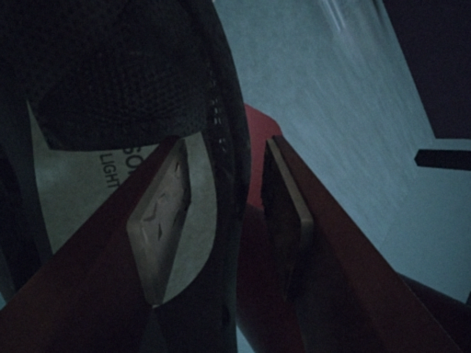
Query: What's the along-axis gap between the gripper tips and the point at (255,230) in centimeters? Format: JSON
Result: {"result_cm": 11.2}
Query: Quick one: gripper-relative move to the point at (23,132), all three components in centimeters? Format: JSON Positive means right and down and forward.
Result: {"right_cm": -7.1, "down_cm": -1.0, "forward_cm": 1.0}
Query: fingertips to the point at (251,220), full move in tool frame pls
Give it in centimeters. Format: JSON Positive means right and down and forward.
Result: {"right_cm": 2.5, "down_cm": 13.9, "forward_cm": 13.4}
